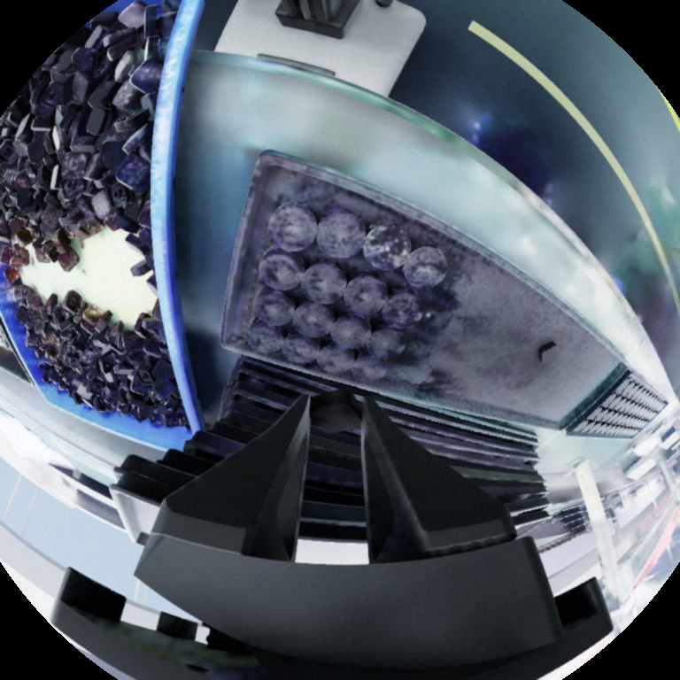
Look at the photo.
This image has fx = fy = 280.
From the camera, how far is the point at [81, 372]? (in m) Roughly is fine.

~0.23 meters

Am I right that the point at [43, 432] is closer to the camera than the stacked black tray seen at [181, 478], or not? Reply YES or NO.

NO

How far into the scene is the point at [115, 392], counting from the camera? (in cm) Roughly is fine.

~24 centimeters

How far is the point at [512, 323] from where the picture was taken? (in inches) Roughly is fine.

~8 inches

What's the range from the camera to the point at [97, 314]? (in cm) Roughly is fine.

~21 centimeters

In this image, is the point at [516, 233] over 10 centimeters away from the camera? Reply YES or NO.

YES

